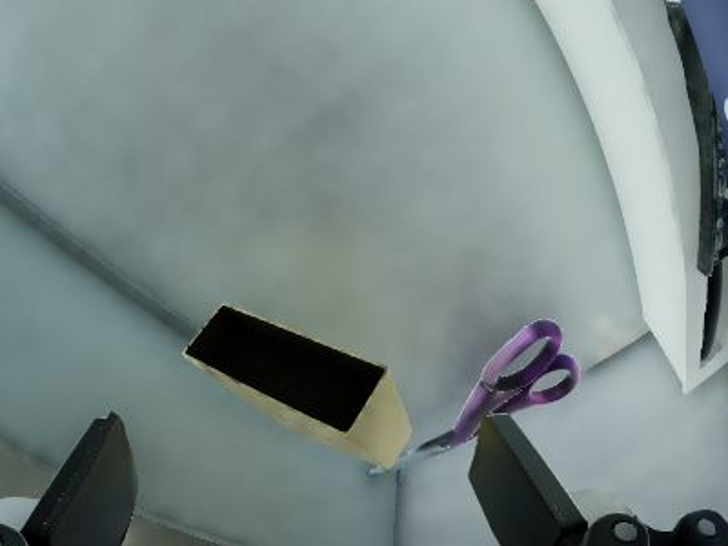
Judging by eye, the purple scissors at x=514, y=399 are 17.1 cm from the camera.
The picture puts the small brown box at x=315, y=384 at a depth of 11.0 cm.
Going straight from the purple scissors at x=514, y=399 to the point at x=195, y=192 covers 14.9 cm.
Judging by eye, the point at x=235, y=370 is 11.4 cm from the camera.
